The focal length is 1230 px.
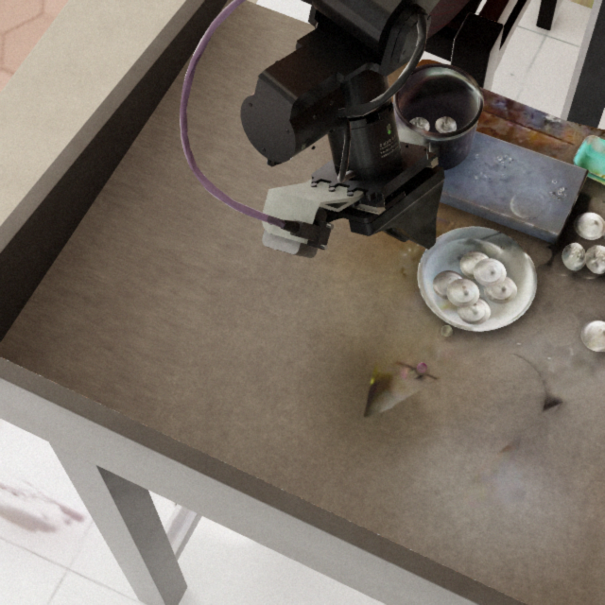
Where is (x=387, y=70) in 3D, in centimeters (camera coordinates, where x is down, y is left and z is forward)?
(-17.4, -6.4, 92.6)

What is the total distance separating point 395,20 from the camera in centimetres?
90.0

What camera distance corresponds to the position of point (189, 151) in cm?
96.6

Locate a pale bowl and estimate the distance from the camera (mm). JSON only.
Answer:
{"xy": [439, 256], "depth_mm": 1124}

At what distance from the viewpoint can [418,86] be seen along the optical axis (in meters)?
1.151

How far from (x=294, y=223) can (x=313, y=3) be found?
6.56 inches

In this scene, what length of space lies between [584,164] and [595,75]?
0.372 metres

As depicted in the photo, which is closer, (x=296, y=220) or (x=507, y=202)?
(x=296, y=220)

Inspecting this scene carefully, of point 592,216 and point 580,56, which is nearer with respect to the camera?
point 592,216

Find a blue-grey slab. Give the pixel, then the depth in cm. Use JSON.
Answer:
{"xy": [526, 183], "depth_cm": 114.6}

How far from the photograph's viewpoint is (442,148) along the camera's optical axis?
1117 millimetres

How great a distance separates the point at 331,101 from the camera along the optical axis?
0.916m

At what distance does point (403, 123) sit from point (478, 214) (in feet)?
0.376

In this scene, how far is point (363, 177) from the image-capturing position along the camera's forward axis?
39.37 inches

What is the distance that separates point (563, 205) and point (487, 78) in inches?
26.67

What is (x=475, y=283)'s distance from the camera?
1.117 metres

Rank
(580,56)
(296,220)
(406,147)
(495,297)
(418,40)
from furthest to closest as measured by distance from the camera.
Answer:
(580,56)
(495,297)
(406,147)
(296,220)
(418,40)

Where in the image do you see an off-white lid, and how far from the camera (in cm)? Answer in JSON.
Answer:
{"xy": [469, 262], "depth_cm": 112.0}

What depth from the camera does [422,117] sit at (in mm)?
1172

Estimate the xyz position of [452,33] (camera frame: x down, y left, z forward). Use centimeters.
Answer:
(-38.2, -21.3, 175.0)

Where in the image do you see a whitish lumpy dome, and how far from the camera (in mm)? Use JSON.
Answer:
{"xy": [572, 250], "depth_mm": 1116}
